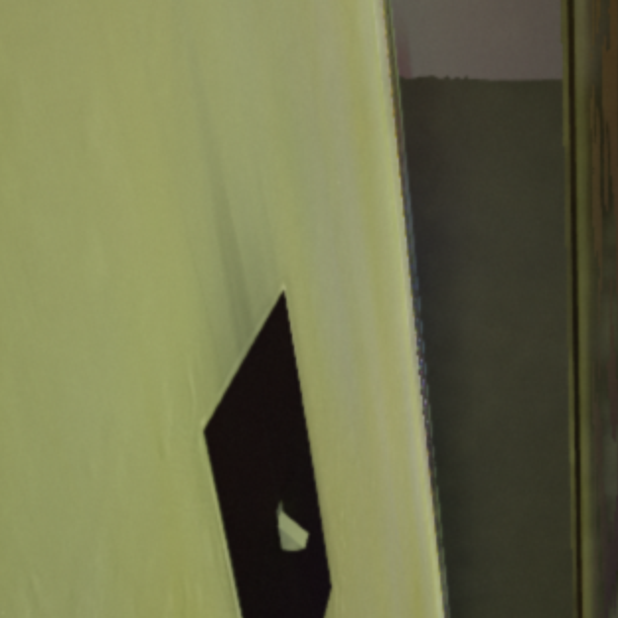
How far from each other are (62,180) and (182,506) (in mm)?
79

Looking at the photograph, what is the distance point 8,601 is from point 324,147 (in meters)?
0.233

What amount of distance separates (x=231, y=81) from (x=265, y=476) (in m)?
0.111

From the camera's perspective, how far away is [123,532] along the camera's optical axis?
156 millimetres

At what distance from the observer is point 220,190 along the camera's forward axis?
0.685 ft

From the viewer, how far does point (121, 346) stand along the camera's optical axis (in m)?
0.156

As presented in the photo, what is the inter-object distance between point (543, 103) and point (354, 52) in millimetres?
174

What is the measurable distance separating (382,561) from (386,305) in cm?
13.5

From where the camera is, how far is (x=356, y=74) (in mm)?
397

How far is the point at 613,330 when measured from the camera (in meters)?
0.339

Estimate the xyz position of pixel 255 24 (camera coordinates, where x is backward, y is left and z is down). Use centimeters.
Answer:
(-24.1, 1.6, -8.5)

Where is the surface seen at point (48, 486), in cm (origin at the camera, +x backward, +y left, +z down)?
(-13.2, 4.0, 2.7)

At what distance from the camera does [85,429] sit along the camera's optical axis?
143mm

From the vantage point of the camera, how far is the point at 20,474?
4.93 inches

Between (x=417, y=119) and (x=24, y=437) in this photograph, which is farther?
(x=417, y=119)

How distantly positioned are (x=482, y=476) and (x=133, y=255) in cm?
53.8

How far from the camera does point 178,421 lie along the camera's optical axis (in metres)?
0.181

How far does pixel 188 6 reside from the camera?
191mm

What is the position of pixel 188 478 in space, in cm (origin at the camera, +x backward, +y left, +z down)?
(-18.6, 2.6, 3.7)
